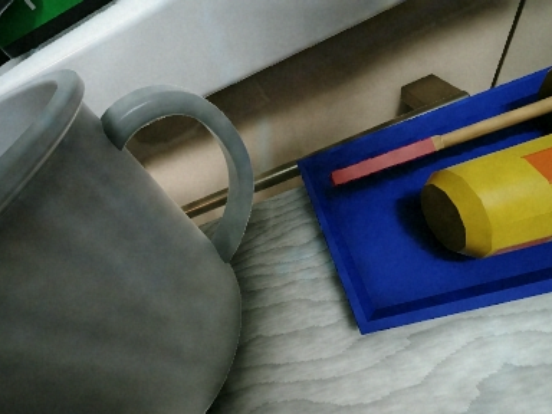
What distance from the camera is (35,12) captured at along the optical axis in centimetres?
13.8

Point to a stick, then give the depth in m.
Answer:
(352, 171), 0.095 m

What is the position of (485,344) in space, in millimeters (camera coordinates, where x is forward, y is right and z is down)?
(73, 55, 37)

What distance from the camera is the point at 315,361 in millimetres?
81

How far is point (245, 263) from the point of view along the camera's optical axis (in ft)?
0.358

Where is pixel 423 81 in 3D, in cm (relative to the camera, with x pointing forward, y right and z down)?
(15.2, 8.2, -7.2)

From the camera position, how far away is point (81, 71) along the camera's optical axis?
0.094 m

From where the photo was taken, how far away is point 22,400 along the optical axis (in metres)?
0.033

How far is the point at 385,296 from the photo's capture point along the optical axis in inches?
3.26

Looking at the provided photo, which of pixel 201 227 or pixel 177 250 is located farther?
pixel 201 227

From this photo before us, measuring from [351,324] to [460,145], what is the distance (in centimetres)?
8.4

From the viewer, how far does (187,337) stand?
0.062 meters

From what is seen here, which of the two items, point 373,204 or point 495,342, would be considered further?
point 373,204

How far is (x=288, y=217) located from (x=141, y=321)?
0.257ft

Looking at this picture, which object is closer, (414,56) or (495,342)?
(495,342)

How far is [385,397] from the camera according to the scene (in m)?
0.071

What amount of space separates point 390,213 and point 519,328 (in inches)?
1.79

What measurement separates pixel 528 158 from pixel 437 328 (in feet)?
0.166
